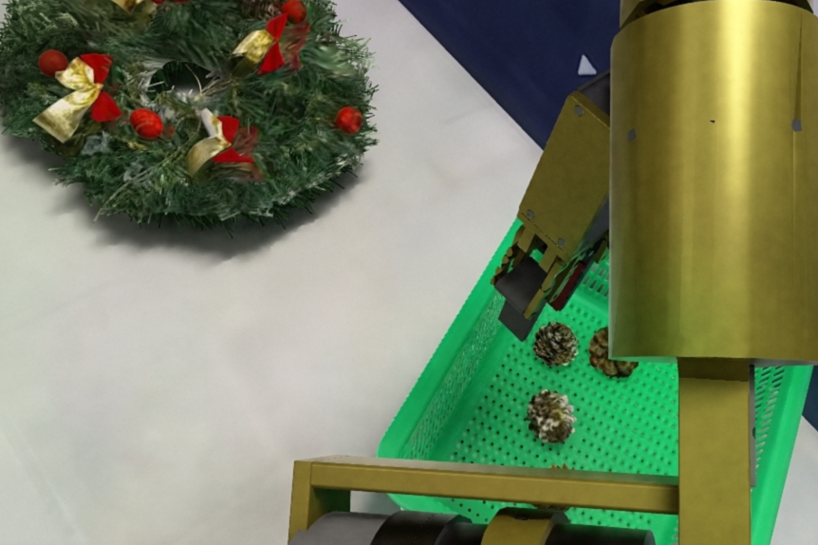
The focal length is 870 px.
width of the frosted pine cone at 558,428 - 4.0cm
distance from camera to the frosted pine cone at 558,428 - 69.1cm
